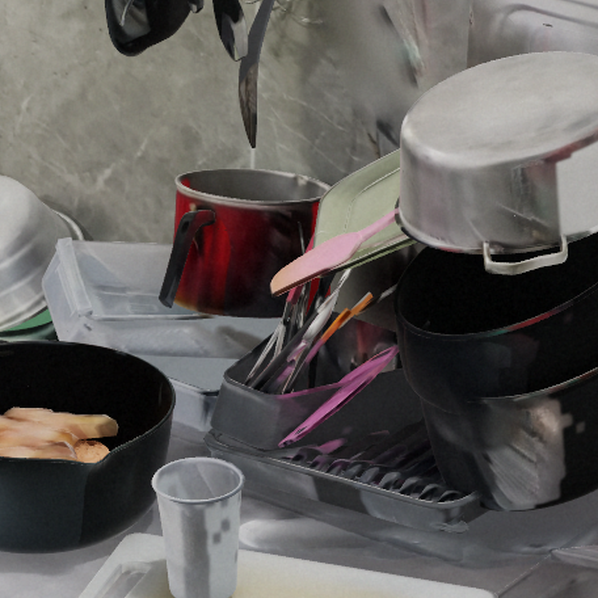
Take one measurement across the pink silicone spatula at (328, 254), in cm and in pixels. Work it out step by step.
True size ≈ 10.4 cm
Edges: (270, 284), (389, 225)
Size in the image = √((389 − 270)² + (284 − 225)²) = 133 px
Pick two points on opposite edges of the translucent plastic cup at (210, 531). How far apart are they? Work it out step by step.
True size ≈ 5.8 cm
Edges: (162, 531), (239, 531)
Size in the image = 239 − 162 = 77 px
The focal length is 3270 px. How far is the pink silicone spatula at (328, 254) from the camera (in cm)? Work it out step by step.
Depth = focal length × true size / size in the image = 3270 × 10.4 / 133 = 255.7 cm
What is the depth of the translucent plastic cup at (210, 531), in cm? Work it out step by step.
Depth = focal length × true size / size in the image = 3270 × 5.8 / 77 = 246.3 cm
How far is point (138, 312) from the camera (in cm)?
279.4
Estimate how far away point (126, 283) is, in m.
2.824
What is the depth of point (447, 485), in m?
2.579
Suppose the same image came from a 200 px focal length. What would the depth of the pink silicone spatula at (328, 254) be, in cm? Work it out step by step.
Depth = focal length × true size / size in the image = 200 × 10.4 / 133 = 15.6 cm
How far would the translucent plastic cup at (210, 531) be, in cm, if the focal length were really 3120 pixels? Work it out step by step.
Depth = focal length × true size / size in the image = 3120 × 5.8 / 77 = 235.0 cm
